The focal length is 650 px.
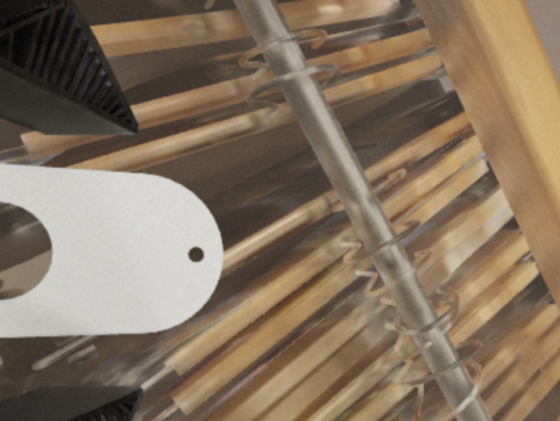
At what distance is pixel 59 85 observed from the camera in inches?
6.11

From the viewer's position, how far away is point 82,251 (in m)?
0.208

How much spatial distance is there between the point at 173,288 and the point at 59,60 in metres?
0.084

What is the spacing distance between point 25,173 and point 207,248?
57 millimetres

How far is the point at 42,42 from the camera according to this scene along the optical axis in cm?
14.9

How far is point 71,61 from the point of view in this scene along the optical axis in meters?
0.160

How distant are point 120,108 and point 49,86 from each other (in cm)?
3.2

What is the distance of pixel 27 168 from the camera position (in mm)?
206

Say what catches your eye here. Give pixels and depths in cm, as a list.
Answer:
- white tag (116,247): 21.1 cm

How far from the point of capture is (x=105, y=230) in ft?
0.690

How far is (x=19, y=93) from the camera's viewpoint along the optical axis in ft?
0.500

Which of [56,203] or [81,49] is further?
[56,203]

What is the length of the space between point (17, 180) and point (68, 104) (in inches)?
2.16

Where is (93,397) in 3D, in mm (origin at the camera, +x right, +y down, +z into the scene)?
(-47, 48, 172)

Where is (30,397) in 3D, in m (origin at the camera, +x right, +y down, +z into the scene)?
(-0.063, 0.048, 0.173)

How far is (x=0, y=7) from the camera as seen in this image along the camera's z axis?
0.136 meters

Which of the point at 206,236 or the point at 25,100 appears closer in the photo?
the point at 25,100
